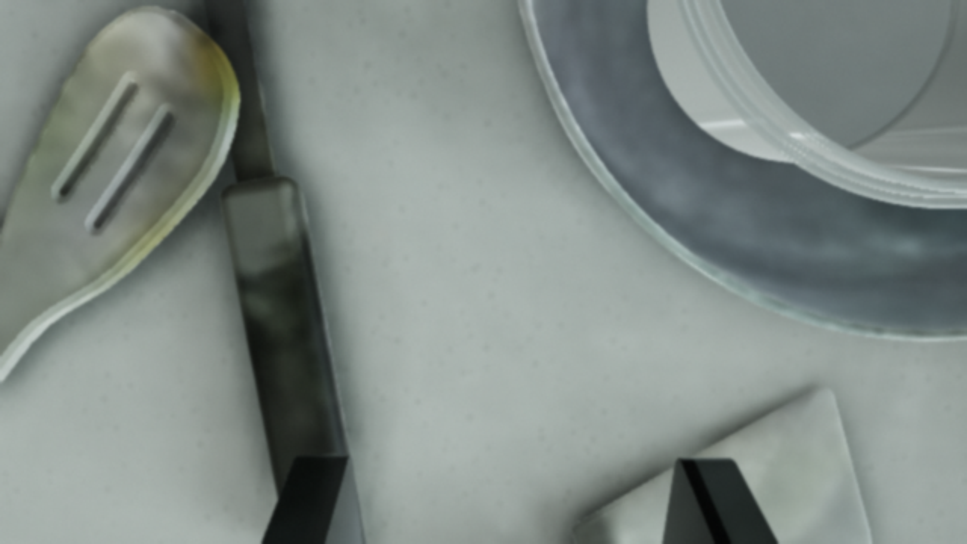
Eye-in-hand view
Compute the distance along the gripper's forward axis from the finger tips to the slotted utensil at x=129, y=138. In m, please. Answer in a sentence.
The slotted utensil at x=129, y=138 is 0.119 m ahead.
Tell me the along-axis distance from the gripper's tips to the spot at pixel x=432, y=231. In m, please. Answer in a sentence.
The spot at pixel x=432, y=231 is 0.121 m ahead.
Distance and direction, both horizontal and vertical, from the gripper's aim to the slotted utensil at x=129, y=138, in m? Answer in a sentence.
The move is 0.107 m to the left and 0.023 m up.
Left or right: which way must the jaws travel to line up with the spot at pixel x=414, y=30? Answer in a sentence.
Pretty sure it's left.
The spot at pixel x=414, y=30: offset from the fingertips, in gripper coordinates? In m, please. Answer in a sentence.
In the tool frame, the offset from the fingertips to the spot at pixel x=414, y=30 is 0.025 m to the left, 0.051 m up and 0.141 m forward.
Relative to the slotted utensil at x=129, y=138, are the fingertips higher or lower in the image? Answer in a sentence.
In the image, the fingertips appear lower than the slotted utensil at x=129, y=138.
